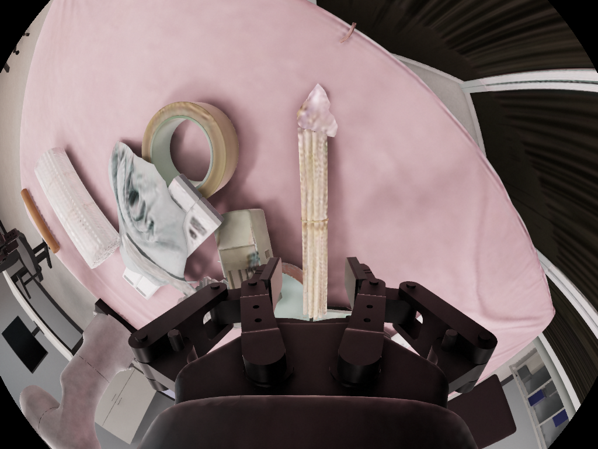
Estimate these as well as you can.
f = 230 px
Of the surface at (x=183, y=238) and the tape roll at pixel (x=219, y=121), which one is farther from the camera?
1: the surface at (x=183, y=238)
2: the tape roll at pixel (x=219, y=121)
1
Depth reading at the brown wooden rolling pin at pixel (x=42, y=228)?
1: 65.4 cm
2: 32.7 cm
2
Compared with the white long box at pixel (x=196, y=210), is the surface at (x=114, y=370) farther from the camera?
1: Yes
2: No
1
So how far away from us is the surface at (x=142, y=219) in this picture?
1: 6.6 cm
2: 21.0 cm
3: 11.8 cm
2
